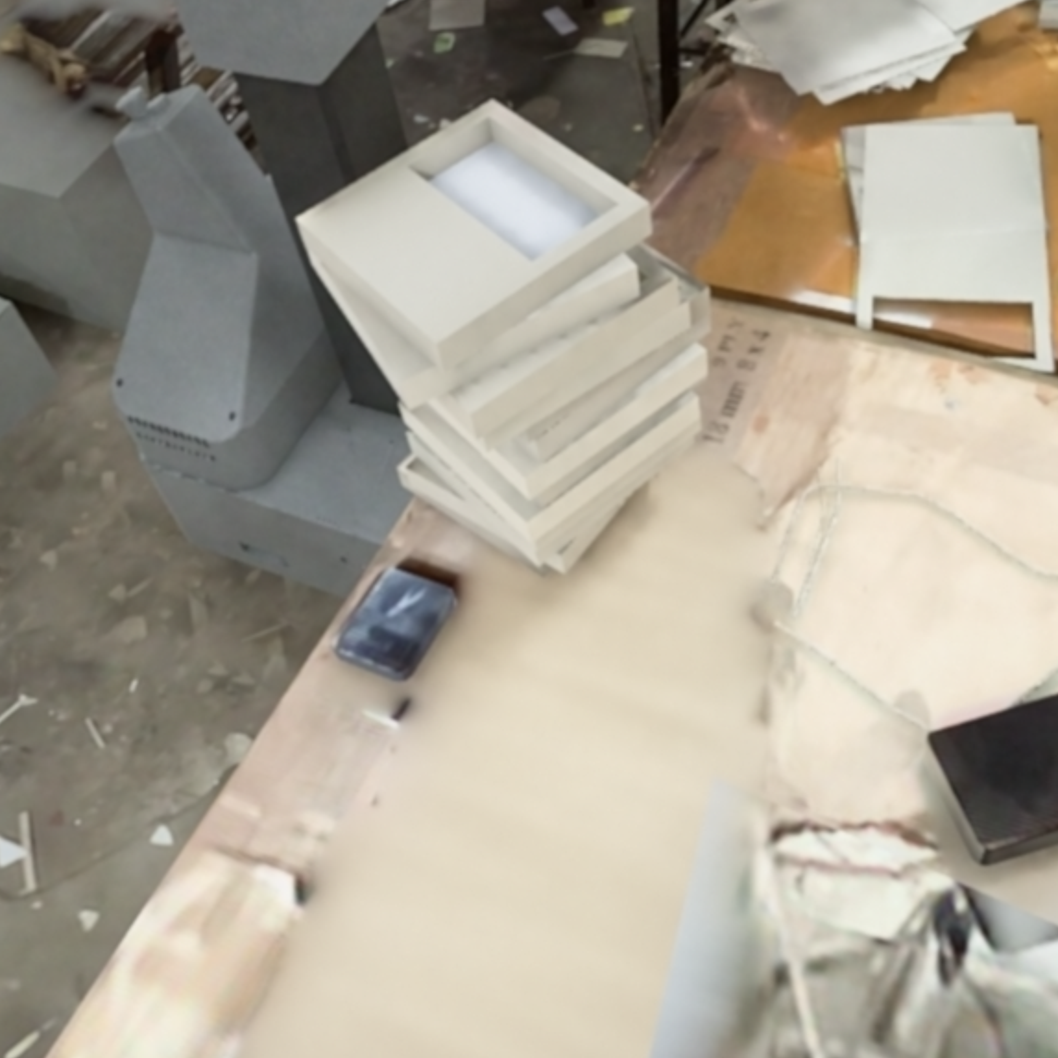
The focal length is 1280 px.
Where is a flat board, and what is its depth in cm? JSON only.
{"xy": [988, 233], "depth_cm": 87.5}
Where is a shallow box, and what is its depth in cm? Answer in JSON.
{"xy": [453, 248], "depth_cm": 58.6}
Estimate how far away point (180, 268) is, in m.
1.646
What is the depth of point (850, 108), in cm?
100.5
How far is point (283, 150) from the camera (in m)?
1.391
